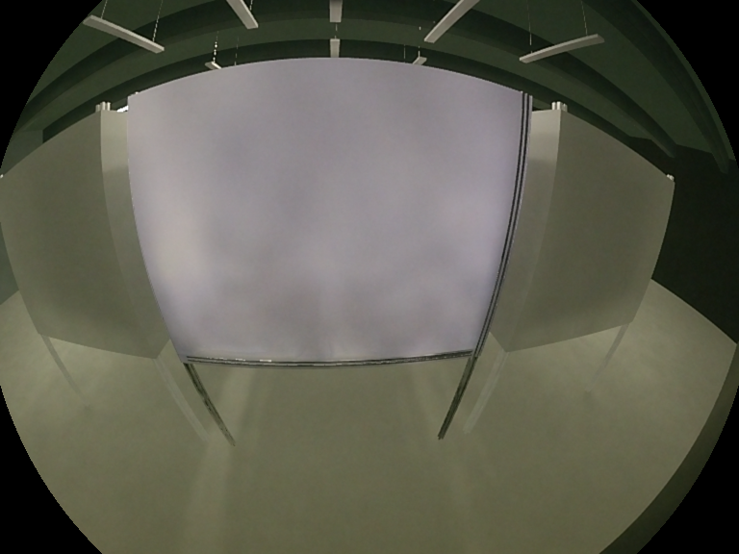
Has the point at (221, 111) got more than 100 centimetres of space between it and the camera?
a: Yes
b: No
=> b: No
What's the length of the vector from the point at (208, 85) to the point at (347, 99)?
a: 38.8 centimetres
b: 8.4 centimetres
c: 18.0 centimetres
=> a: 38.8 centimetres
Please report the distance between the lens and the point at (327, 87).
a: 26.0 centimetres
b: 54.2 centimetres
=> b: 54.2 centimetres
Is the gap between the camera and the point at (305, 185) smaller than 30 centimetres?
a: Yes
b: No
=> b: No
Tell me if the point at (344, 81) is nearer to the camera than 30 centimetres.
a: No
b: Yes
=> a: No
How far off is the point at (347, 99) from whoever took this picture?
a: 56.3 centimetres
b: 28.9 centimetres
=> a: 56.3 centimetres
